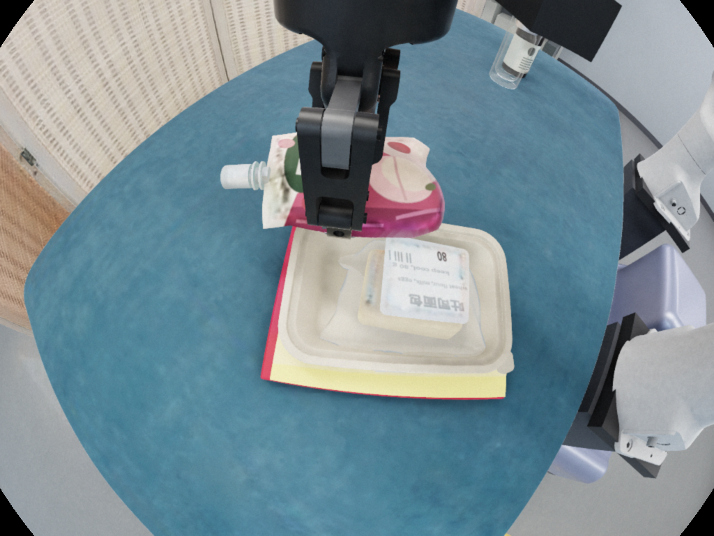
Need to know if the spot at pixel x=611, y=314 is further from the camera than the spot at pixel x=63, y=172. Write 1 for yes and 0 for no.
1
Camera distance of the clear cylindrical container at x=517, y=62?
approximately 40.0 cm
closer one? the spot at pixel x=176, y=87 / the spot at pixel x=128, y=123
the spot at pixel x=128, y=123
